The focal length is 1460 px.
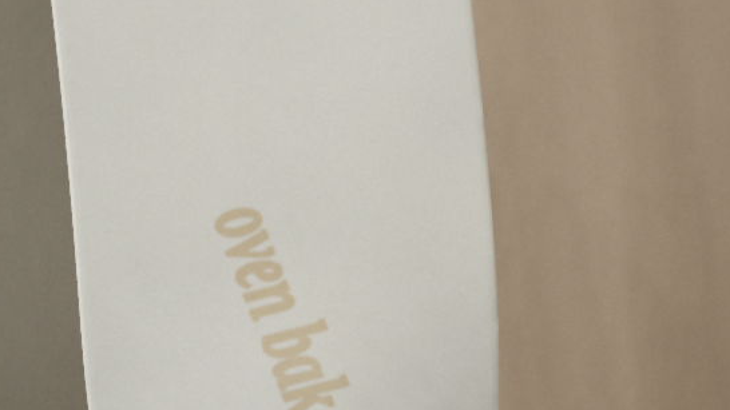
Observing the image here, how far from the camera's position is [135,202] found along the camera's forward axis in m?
0.135

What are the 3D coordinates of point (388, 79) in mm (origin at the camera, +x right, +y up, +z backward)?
(2, 12, -137)

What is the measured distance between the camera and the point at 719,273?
0.204 m

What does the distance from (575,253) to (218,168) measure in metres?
0.097

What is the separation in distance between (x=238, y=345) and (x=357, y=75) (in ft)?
0.090

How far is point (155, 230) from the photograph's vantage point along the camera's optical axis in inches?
5.31

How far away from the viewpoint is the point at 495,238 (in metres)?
0.232

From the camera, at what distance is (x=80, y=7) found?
0.135 m

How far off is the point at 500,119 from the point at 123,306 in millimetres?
108

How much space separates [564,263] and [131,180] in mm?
102

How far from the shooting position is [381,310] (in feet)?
0.444

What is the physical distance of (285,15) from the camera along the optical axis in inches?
5.37

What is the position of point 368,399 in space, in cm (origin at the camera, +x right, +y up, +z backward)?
(0.0, -1.8, -13.4)

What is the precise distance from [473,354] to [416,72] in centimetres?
2.7

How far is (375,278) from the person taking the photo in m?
0.135

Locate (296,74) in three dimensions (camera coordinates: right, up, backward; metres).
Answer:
(-0.006, 0.012, -0.136)

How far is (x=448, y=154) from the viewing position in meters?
0.137
